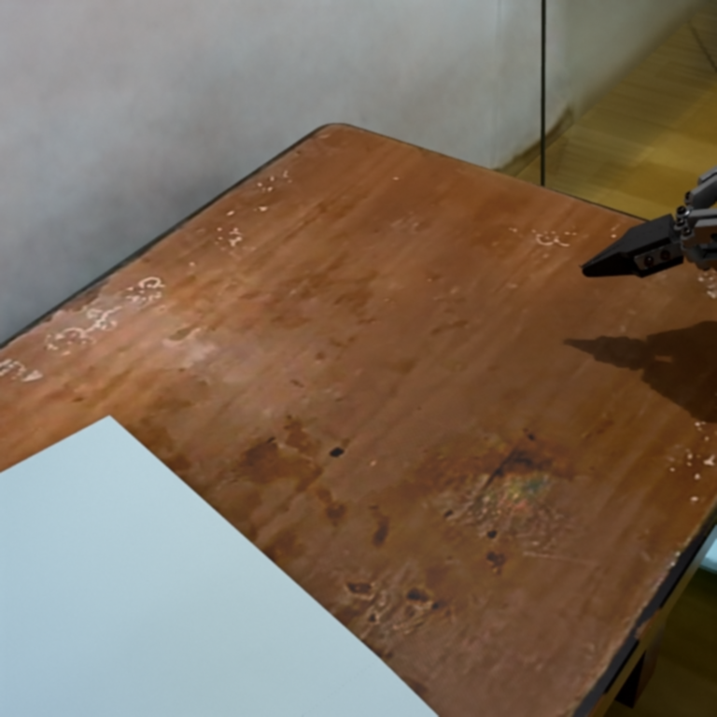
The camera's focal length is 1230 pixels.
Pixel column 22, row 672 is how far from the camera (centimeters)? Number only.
56.3

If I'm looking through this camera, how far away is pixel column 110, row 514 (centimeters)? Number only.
64.0

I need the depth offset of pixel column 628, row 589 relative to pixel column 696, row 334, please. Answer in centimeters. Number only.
-15.8

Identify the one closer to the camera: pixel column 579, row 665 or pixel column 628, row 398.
pixel column 579, row 665

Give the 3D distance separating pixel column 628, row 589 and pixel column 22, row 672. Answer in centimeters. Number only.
29.2

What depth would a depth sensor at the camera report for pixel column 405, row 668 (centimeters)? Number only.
57.4

